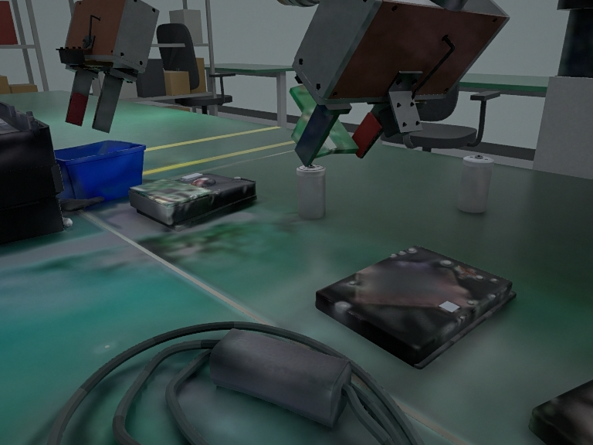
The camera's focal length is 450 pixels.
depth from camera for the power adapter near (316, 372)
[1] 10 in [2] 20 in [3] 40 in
1

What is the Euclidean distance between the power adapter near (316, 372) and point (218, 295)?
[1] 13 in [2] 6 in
2

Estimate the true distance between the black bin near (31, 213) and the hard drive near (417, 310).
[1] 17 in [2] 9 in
1

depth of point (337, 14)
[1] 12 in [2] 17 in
1

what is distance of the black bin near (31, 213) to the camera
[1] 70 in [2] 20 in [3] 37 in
2

